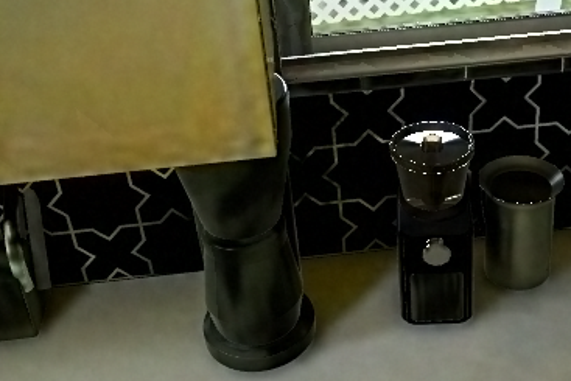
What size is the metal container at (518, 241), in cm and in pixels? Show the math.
True size ≈ 21.1 cm
Edge pixels: (502, 287), (524, 155)
Apparent size = √((524 - 502)² + (287 - 155)²) = 134 px
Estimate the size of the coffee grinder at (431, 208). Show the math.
True size ≈ 30.7 cm
Edge pixels: (431, 121), (431, 325)
Apparent size = 325 - 121 = 204 px
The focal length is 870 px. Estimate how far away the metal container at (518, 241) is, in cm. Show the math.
Depth = focal length · true size / apparent size = 870 · 21.1 / 134 = 137.0 cm
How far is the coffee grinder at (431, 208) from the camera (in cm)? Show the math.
Depth = focal length · true size / apparent size = 870 · 30.7 / 204 = 130.9 cm
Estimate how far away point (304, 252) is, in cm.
146.9
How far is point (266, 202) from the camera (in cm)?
114.5
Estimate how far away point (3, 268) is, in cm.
130.2
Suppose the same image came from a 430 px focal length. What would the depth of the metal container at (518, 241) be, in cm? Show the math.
Depth = focal length · true size / apparent size = 430 · 21.1 / 134 = 67.7 cm
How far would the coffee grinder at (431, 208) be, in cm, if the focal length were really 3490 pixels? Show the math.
Depth = focal length · true size / apparent size = 3490 · 30.7 / 204 = 525.2 cm
